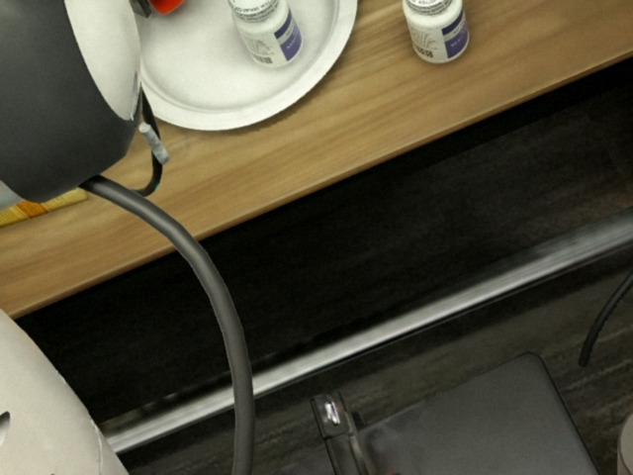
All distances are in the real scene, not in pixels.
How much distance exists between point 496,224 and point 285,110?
3.650ft

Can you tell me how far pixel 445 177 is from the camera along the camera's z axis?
2.093 metres

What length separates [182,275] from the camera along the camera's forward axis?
2134mm

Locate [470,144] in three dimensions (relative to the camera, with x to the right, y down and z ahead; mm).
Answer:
(272, -164, 2088)

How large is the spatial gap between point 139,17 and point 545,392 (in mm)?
474

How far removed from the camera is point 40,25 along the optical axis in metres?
0.349

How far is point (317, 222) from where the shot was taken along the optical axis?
83.27 inches

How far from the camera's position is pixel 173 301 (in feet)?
6.951

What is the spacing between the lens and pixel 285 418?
1.990 m

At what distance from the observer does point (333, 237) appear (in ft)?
6.880

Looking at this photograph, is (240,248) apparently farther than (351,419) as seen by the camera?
Yes

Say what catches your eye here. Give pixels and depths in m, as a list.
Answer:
- white pill bottle (451, 30): 0.924 m

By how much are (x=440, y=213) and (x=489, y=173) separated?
11.1 cm

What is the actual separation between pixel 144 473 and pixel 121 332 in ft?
0.865

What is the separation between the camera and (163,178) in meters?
0.982

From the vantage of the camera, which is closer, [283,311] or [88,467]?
[88,467]

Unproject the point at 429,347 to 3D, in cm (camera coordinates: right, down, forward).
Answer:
(19.0, 18.5, 198.1)

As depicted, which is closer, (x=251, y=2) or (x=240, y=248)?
(x=251, y=2)
